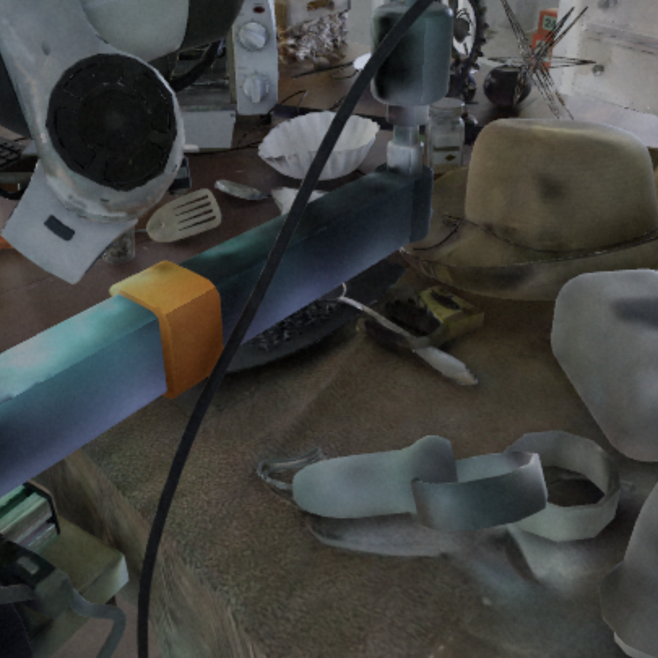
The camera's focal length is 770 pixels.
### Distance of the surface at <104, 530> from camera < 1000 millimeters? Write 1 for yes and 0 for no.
1

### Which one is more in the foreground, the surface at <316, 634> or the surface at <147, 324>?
surface at <147, 324>

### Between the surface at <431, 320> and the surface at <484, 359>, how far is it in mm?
59

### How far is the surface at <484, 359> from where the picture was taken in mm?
673

